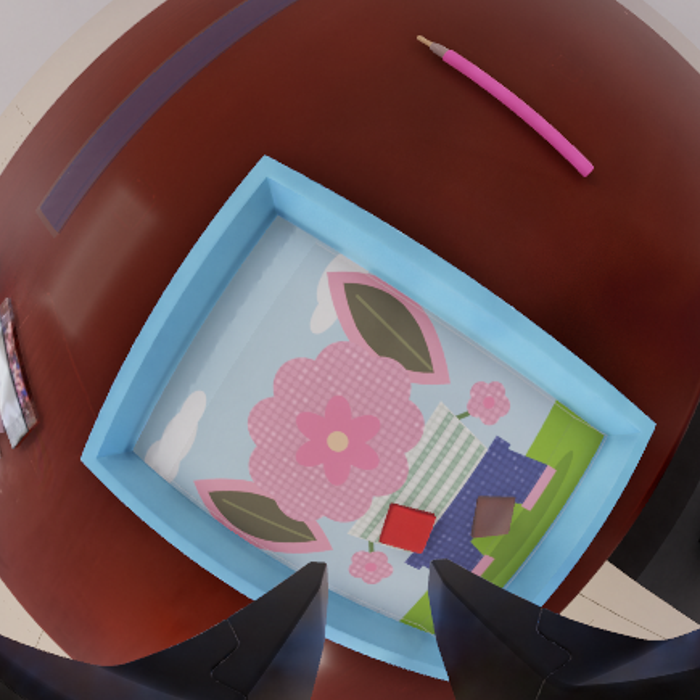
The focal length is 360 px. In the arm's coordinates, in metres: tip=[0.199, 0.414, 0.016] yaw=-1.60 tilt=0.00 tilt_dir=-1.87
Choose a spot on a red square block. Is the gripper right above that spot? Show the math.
Red square block: pixel (412, 531)
Going straight down, the gripper lands at: (372, 511)
Offset right in the image ≈ 0.014 m
Offset up in the image ≈ -0.008 m
Image right, in the arm's axes = (cos(yaw), sin(yaw)) = (cos(-1.60), sin(-1.60)) = (-0.029, -1.000)
Image up, in the arm's axes = (-sin(yaw), cos(yaw)) = (1.000, -0.029)
Move = offset right · image right + offset up · image up = 0.014 · (-0.029, -1.000) + (-0.008) · (1.000, -0.029) = (-0.008, -0.014) m
Goal = tip + move = (0.199, 0.414) + (-0.008, -0.014) = (0.191, 0.400) m
Length of the move = √((-0.008)² + (-0.014)²) = 0.016 m
Lined up (within 0.02 m)? 0.016 < 0.02, so yes
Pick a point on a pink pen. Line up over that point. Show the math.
Pink pen: pixel (523, 108)
Going straight down, the gripper lands at: (372, 511)
Offset right in the image ≈ 0.070 m
Offset up in the image ≈ 0.167 m
Image right, in the arm's axes = (cos(yaw), sin(yaw)) = (cos(-1.60), sin(-1.60)) = (-0.029, -1.000)
Image up, in the arm's axes = (-sin(yaw), cos(yaw)) = (1.000, -0.029)
Move = offset right · image right + offset up · image up = 0.070 · (-0.029, -1.000) + 0.167 · (1.000, -0.029) = (0.165, -0.075) m
Goal = tip + move = (0.199, 0.414) + (0.165, -0.075) = (0.364, 0.339) m
Length of the move = √(0.165² + (-0.075)²) = 0.181 m
Lined up to begin with (within 0.02 m)? 0.181 ≥ 0.02, so no
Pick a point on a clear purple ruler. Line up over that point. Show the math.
Clear purple ruler: pixel (82, 164)
Going straight down, the gripper lands at: (372, 511)
Offset right in the image ≈ -0.148 m
Offset up in the image ≈ 0.151 m
Image right, in the arm's axes = (cos(yaw), sin(yaw)) = (cos(-1.60), sin(-1.60)) = (-0.029, -1.000)
Image up, in the arm's axes = (-sin(yaw), cos(yaw)) = (1.000, -0.029)
Move = offset right · image right + offset up · image up = -0.148 · (-0.029, -1.000) + 0.151 · (1.000, -0.029) = (0.155, 0.144) m
Goal = tip + move = (0.199, 0.414) + (0.155, 0.144) = (0.354, 0.558) m
Length of the move = √(0.155² + 0.144²) = 0.212 m
Lined up to begin with (within 0.02 m)? 0.212 ≥ 0.02, so no
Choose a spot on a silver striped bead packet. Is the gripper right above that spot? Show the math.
Silver striped bead packet: pixel (8, 396)
Going straight down, the gripper lands at: (372, 511)
Offset right in the image ≈ -0.185 m
Offset up in the image ≈ 0.031 m
Image right, in the arm's axes = (cos(yaw), sin(yaw)) = (cos(-1.60), sin(-1.60)) = (-0.029, -1.000)
Image up, in the arm's axes = (-sin(yaw), cos(yaw)) = (1.000, -0.029)
Move = offset right · image right + offset up · image up = -0.185 · (-0.029, -1.000) + 0.031 · (1.000, -0.029) = (0.036, 0.184) m
Goal = tip + move = (0.199, 0.414) + (0.036, 0.184) = (0.235, 0.598) m
Length of the move = √(0.036² + 0.184²) = 0.187 m
Lined up (within 0.02 m)? 0.187 ≥ 0.02, so no
